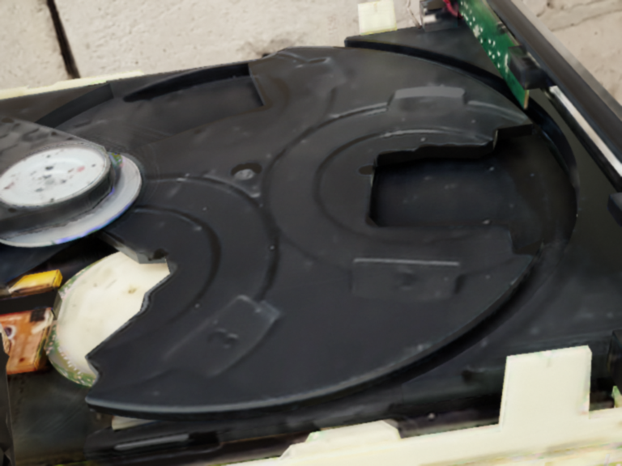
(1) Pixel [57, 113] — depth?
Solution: 372 mm
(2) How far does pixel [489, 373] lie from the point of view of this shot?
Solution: 207 mm
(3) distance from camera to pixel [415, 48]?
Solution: 377 mm
